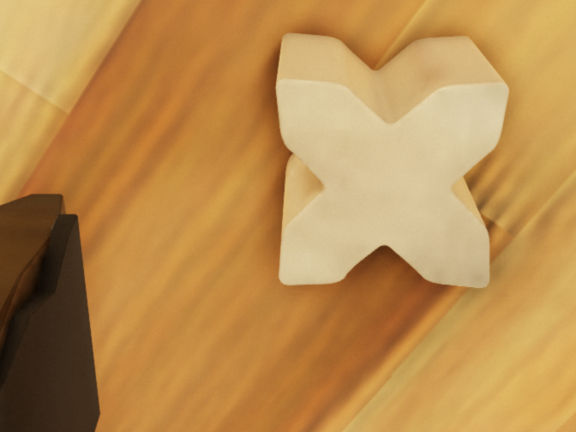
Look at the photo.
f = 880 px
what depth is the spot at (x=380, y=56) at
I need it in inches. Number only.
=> 4.6
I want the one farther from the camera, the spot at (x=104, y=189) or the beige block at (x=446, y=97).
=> spot at (x=104, y=189)
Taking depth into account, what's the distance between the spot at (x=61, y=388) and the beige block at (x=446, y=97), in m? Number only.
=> 0.049
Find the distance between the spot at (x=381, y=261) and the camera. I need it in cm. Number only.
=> 12.8
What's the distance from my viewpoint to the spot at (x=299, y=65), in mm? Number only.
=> 99
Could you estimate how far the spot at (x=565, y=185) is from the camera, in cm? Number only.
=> 12.3
